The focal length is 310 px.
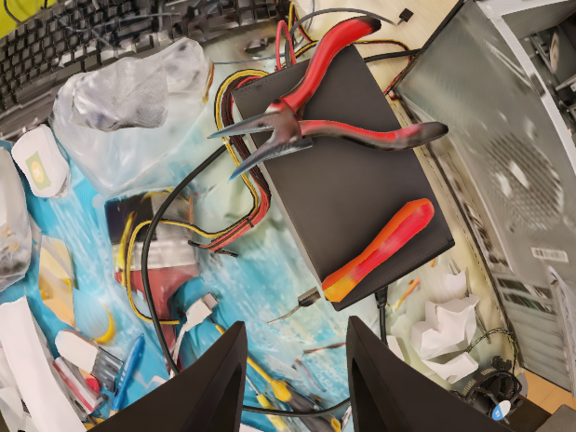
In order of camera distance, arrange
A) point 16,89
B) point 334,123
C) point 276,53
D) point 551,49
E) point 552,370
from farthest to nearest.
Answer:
point 551,49, point 16,89, point 552,370, point 276,53, point 334,123

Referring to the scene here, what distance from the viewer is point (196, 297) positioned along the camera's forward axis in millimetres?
326

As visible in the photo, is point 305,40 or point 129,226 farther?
point 305,40

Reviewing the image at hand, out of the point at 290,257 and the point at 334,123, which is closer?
the point at 334,123

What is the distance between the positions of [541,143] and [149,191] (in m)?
0.364

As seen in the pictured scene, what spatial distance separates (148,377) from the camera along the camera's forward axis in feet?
1.052

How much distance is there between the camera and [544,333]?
9.99 inches

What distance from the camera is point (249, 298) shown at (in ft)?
1.075

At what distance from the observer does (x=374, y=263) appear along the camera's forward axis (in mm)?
163

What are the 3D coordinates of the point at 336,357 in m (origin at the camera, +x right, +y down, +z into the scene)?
(0.053, 0.160, 0.327)

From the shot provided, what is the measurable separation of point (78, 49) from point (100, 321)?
1.093 feet

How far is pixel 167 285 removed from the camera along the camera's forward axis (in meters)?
0.314

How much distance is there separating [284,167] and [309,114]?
35 millimetres

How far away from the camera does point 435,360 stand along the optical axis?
0.328m

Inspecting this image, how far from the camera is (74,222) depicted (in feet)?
1.071

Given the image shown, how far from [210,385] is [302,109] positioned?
0.152 m

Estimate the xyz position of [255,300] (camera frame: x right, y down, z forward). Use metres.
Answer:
(-0.035, 0.090, 0.328)
